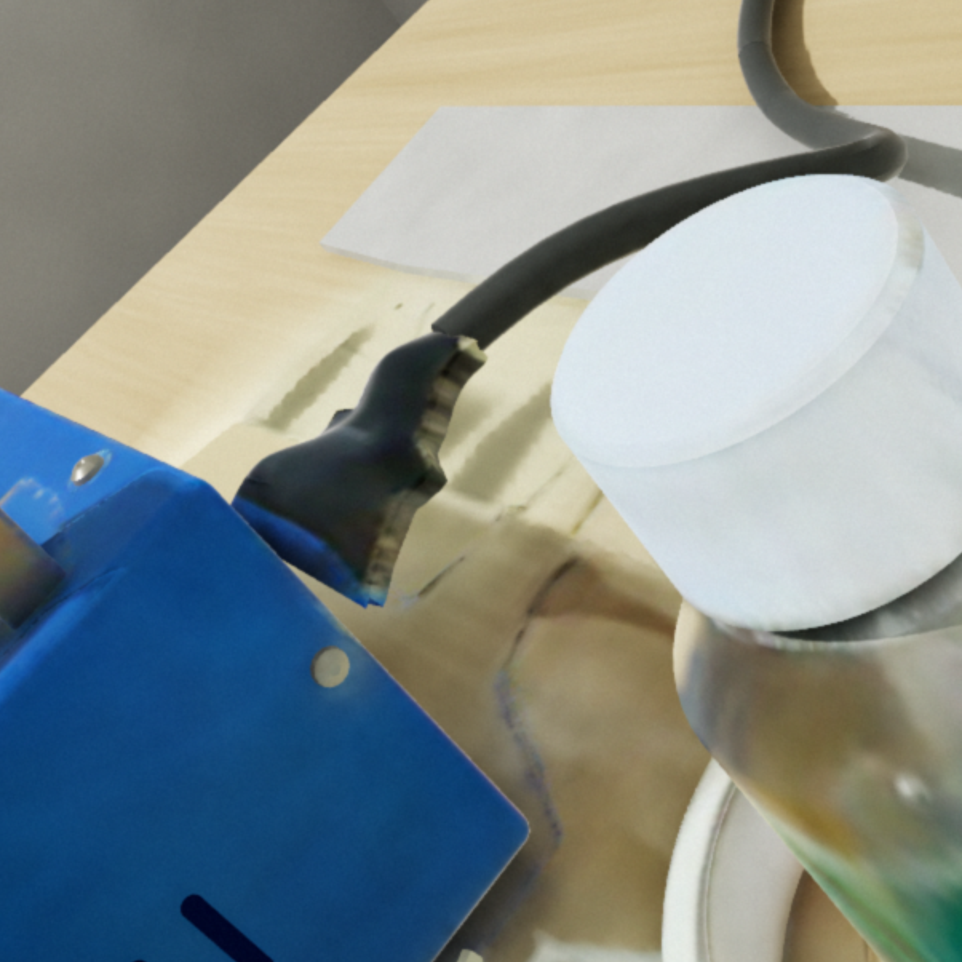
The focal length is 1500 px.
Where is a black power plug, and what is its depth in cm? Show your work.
Pixel: (401, 409)
Endpoints: (298, 570), (418, 337)
Span in the image = √((418 - 298)² + (570 - 337)²) = 262 px
Physical span ≈ 4.3 cm
Depth = focal length · physical span / span in the image = 1500 · 4.3 / 262 = 24.6 cm
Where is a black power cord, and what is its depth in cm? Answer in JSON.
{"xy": [496, 296], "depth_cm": 25.3}
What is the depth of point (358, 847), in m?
0.23
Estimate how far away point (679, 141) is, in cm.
41.3
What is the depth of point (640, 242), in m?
0.26
